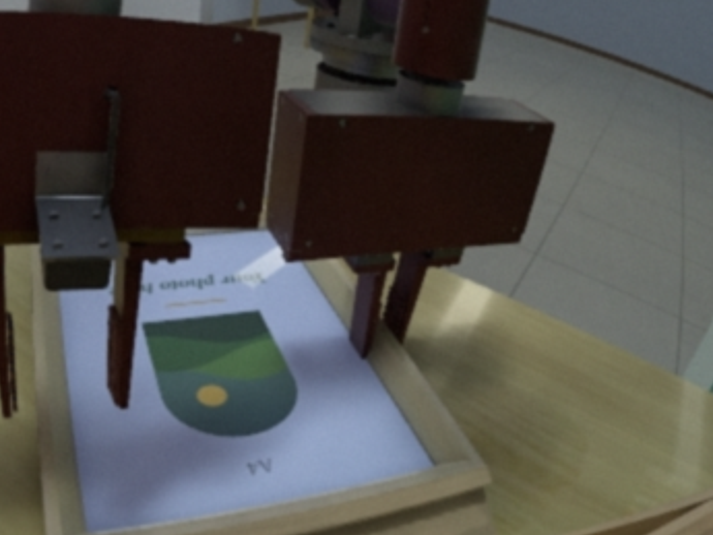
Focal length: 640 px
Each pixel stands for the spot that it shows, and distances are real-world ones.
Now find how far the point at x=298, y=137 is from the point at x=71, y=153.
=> ~0.124 meters
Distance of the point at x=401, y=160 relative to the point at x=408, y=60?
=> ~0.052 meters
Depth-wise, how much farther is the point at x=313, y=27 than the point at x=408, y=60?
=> ~0.275 meters
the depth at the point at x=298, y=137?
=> ~0.311 meters
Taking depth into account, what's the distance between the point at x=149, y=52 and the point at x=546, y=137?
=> ~0.243 meters
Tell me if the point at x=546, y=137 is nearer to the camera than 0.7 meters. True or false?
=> true
